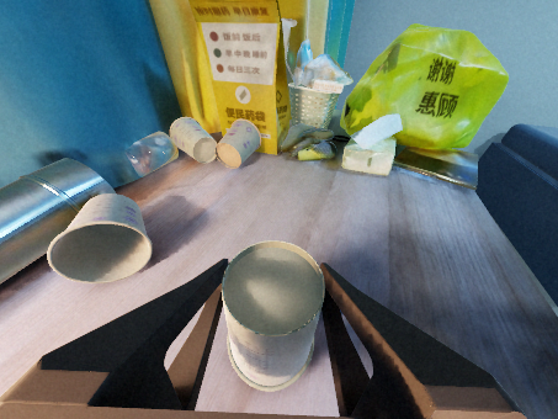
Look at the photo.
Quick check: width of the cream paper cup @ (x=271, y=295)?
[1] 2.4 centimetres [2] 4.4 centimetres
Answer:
2
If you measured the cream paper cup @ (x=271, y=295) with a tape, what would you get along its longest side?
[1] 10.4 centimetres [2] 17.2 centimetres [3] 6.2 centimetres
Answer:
1
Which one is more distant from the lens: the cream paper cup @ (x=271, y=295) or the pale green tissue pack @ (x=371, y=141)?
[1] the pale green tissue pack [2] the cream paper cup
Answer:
1
